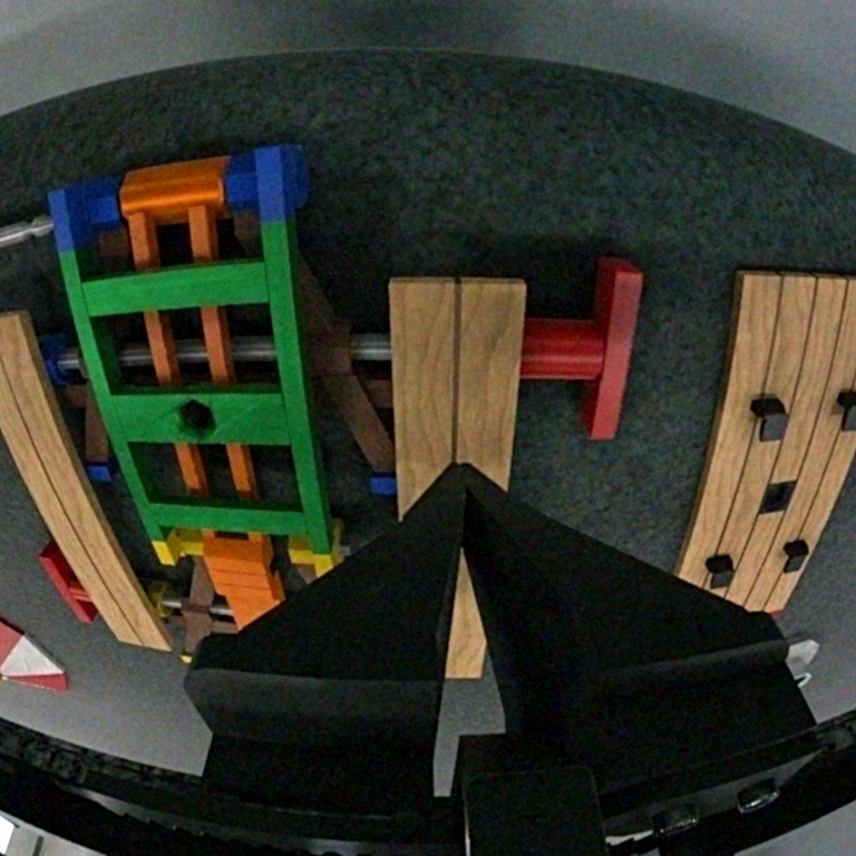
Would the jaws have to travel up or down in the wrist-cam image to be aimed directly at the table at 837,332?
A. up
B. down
A
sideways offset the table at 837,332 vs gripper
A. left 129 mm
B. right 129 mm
B
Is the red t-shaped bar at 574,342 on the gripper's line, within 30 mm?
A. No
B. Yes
A
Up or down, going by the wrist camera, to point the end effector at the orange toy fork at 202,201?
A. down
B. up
B
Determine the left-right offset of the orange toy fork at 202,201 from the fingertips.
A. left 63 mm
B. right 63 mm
A
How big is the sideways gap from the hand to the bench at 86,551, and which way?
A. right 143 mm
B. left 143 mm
B
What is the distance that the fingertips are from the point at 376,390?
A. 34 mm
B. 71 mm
A
